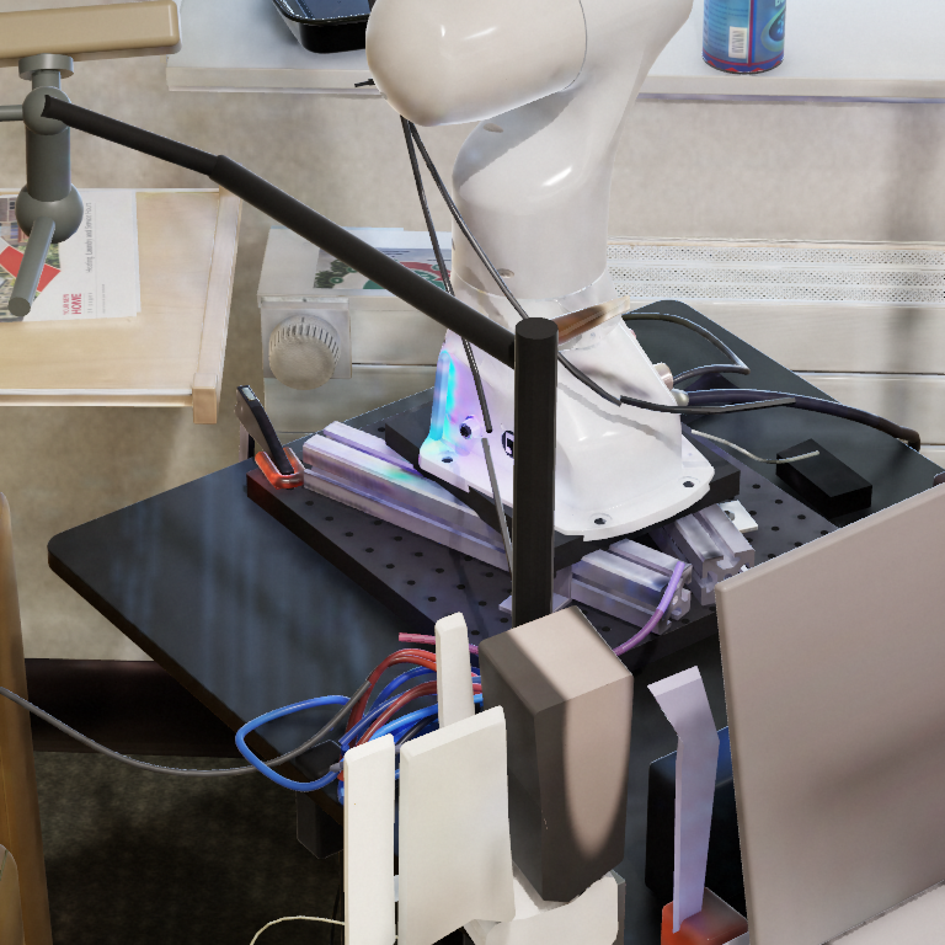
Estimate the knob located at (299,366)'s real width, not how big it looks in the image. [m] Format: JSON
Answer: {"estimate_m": 0.06}
